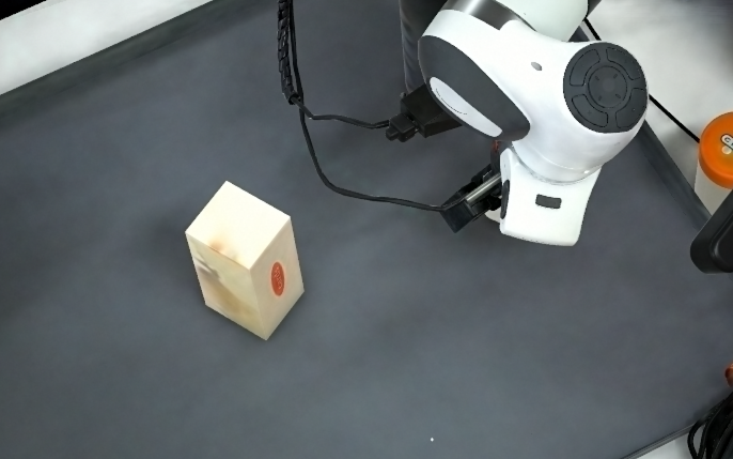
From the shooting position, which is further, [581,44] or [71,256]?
[71,256]

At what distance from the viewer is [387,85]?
2016 mm

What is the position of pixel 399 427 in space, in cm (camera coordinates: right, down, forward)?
(2.8, 17.3, 183.7)

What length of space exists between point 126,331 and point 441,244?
29.7 cm

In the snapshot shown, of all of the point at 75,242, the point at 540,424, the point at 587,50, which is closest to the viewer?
the point at 587,50

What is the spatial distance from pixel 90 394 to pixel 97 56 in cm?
35.2

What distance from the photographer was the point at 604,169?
6.411ft

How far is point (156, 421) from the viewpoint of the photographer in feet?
6.085

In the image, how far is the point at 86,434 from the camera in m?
1.852

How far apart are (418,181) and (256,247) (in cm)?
23.6

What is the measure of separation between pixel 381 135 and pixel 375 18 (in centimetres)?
13.5

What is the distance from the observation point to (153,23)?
2.073m

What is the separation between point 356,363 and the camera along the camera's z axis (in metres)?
1.871

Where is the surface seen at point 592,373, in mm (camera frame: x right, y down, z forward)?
(199, 127, 1851)

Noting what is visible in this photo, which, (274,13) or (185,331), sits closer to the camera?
(185,331)

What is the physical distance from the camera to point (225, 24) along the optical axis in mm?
2063

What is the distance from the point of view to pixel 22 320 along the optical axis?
6.276ft

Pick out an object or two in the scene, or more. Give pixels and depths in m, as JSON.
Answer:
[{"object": "cream box", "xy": [236, 279], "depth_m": 1.809}]
